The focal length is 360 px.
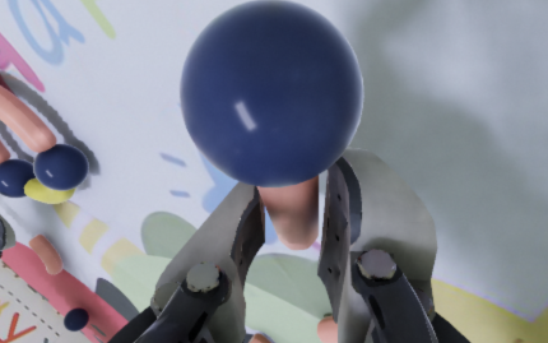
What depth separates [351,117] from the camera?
0.061 m

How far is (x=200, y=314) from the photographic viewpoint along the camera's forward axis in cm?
7.4

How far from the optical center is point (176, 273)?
3.61 inches

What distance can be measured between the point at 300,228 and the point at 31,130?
0.726 ft

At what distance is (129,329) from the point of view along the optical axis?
0.086 metres

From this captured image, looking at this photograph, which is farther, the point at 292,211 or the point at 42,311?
the point at 42,311

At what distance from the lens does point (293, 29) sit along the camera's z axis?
0.182 feet

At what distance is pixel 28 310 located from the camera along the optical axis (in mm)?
681

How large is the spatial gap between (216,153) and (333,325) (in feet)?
0.705

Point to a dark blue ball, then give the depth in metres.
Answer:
(55, 171), 0.257 metres

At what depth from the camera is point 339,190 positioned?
9.3 cm

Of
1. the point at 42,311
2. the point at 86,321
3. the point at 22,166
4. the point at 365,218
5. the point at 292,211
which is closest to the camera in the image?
the point at 365,218

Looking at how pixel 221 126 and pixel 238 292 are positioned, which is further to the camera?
pixel 238 292

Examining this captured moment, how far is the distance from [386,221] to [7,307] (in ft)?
2.647

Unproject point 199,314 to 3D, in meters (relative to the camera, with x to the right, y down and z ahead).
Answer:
(-0.015, 0.030, 0.074)

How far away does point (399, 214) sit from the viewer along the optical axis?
0.078m

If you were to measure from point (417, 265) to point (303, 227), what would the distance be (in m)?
0.048

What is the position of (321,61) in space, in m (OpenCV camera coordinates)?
(0.008, -0.017, 0.055)
